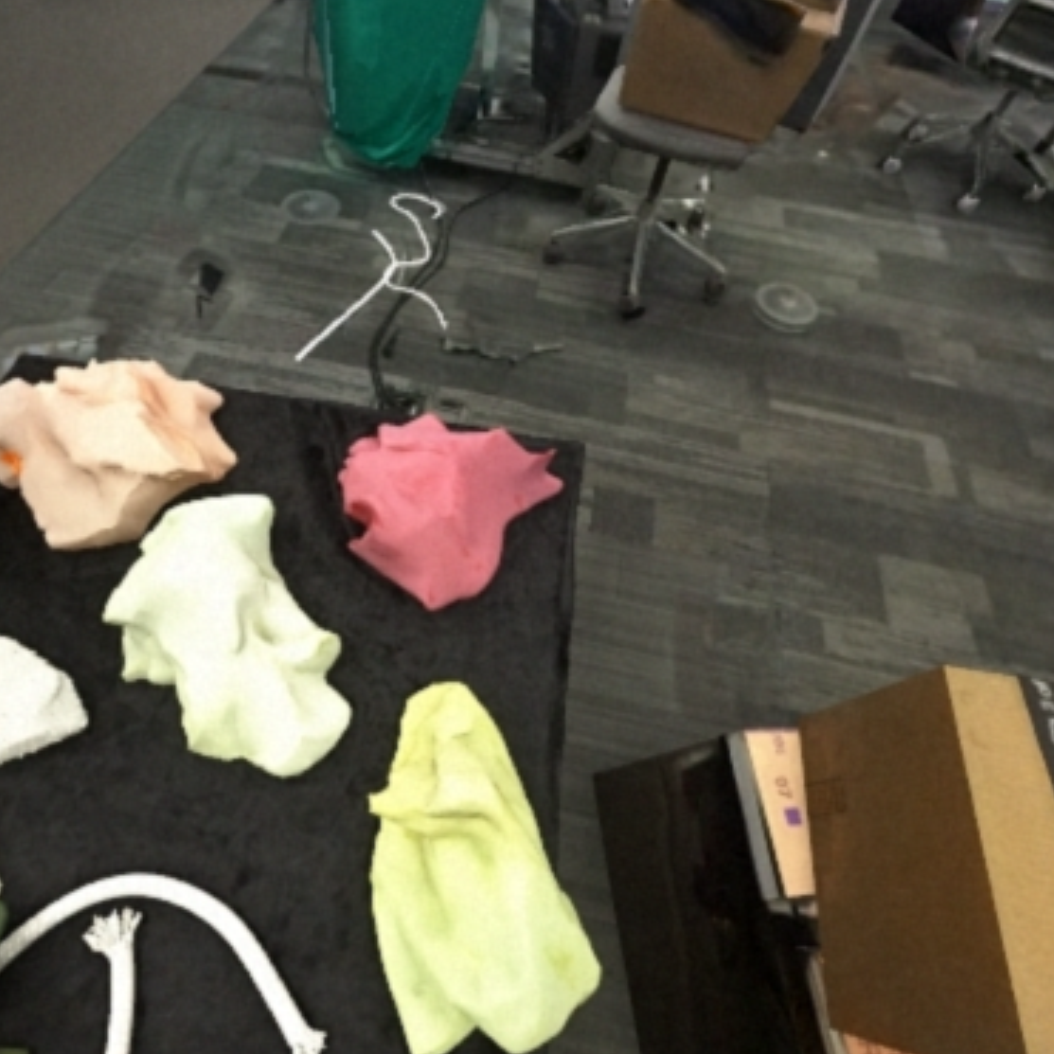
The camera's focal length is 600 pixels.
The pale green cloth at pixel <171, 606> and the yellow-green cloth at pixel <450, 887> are 27 centimetres apart.
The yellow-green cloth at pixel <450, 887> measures 12 centimetres across.
